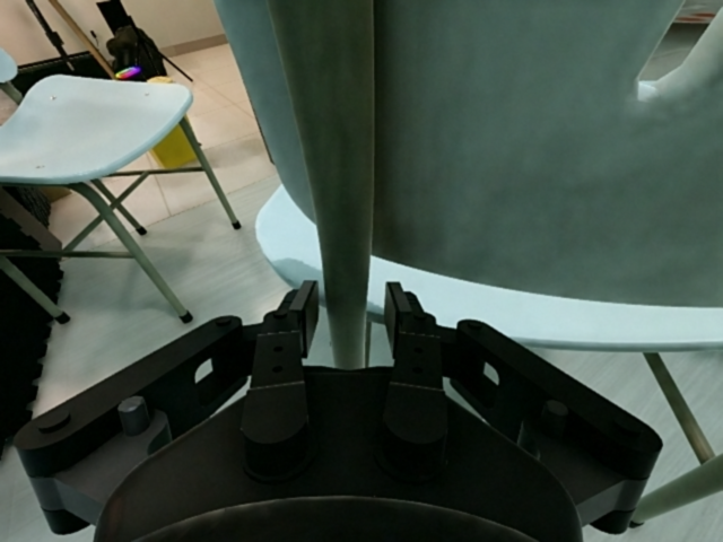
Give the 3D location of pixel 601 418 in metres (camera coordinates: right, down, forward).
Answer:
(0.054, 0.033, 0.070)

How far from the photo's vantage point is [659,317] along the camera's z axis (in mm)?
193

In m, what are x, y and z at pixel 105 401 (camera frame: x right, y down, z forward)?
(-0.058, 0.030, 0.071)

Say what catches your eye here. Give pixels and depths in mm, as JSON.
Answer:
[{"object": "white chair", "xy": [73, 132], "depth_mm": 688}]

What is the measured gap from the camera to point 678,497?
0.322 m

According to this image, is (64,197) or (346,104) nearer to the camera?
(346,104)

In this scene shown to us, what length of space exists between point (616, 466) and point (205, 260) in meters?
1.026

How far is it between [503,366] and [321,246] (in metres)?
0.073

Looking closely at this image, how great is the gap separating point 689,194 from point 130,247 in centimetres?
76.5

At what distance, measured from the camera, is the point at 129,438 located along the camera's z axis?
7.0 cm

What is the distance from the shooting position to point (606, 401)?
7.5cm

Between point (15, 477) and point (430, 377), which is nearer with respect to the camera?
point (430, 377)

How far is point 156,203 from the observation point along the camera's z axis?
1240 millimetres

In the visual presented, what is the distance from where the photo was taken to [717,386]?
21.38 inches

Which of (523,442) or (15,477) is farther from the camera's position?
(15,477)

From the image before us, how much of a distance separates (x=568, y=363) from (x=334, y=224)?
0.675 m

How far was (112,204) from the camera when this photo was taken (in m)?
0.776

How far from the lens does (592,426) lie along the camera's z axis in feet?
0.222
